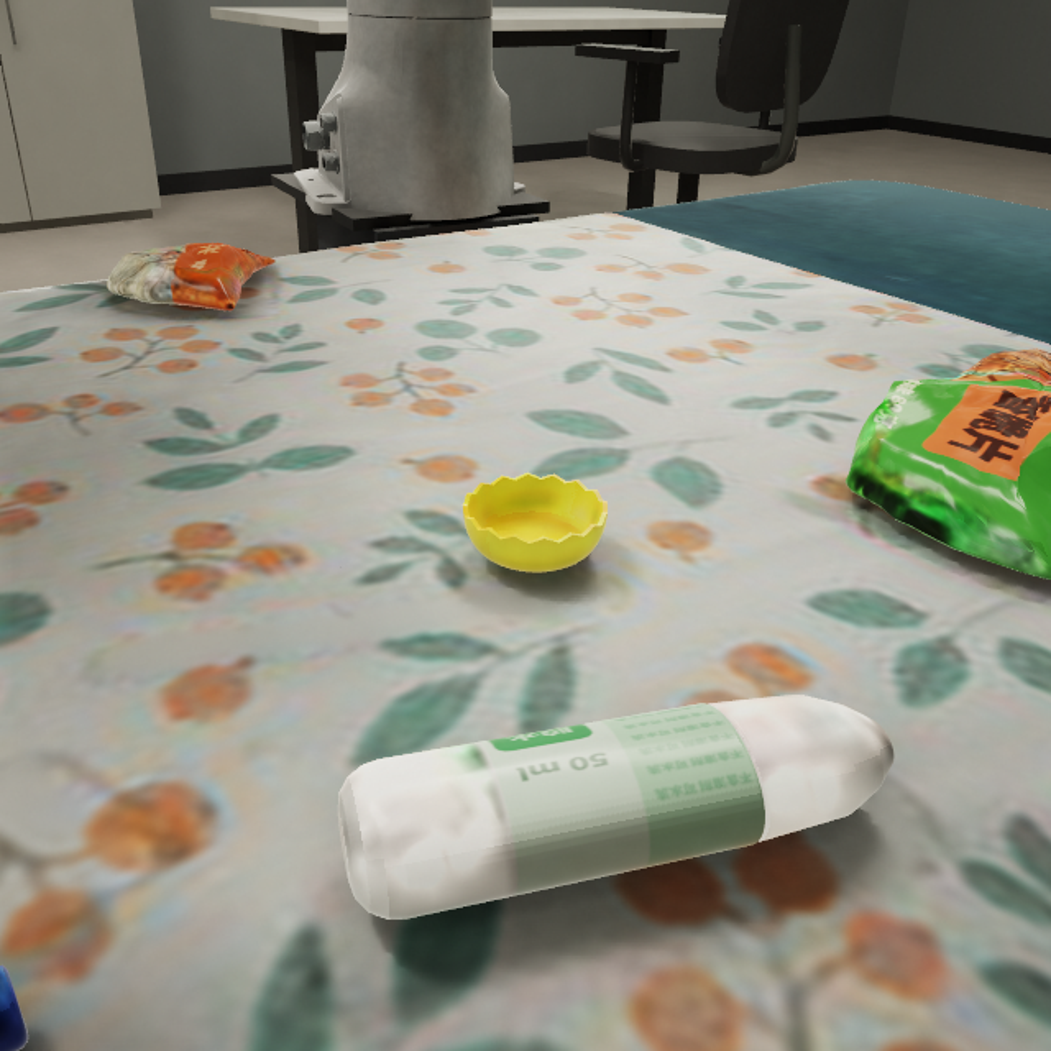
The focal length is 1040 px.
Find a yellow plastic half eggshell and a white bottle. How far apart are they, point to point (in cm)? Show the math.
Yellow plastic half eggshell: pixel (564, 511), depth ≈ 36.3 cm
White bottle: pixel (614, 798), depth ≈ 21.4 cm
Difference across the image ≈ 6.1 cm
Depth difference = 36.3 - 21.4 = 14.9 cm
Straight-line distance = √(difference across the image² + depth difference²) = √(6.1² + 14.9²) = 16.1 cm
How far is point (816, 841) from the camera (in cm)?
24.0
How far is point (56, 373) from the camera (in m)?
0.50
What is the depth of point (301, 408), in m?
0.47
